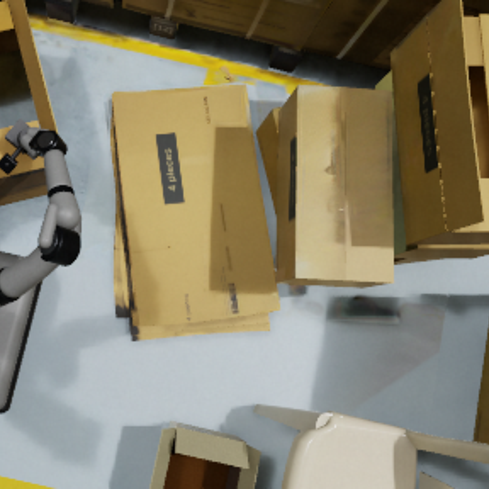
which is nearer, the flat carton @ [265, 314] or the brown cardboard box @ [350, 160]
the brown cardboard box
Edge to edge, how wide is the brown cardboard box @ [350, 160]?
1.1ft
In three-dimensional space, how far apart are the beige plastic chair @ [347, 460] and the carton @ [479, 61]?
3.5ft
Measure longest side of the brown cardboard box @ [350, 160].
1.8ft
